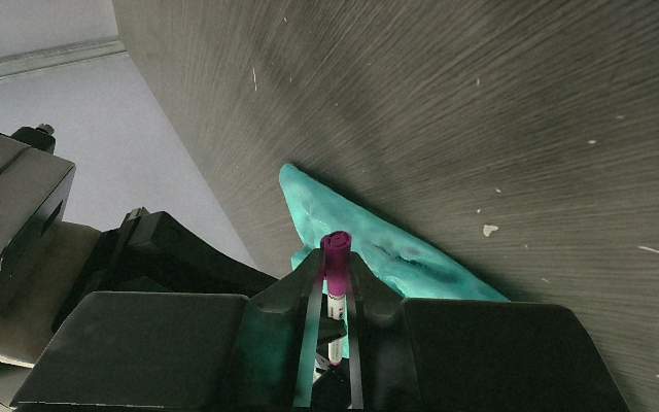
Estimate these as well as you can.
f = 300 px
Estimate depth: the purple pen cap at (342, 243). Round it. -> ~0.13 m
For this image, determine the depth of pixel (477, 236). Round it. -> ~0.18 m
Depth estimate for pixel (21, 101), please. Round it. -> ~0.59 m
